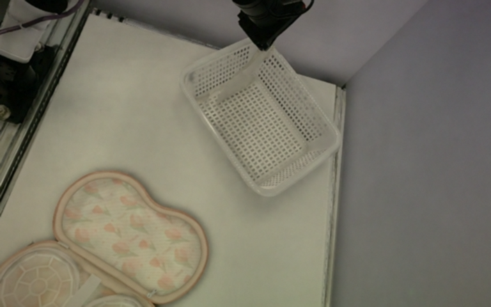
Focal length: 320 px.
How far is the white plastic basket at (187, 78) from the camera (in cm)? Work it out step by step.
Physical size ~ 35.6 cm
Edge pixels: (217, 50), (305, 175)
Size in pixels = sqrt((305 - 217)**2 + (175 - 50)**2) = 153 px
Depth = focal length * physical size / size in pixels = 320 * 35.6 / 153 = 74.5 cm
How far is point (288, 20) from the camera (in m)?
0.51
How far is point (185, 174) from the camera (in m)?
0.75
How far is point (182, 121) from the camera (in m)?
0.80
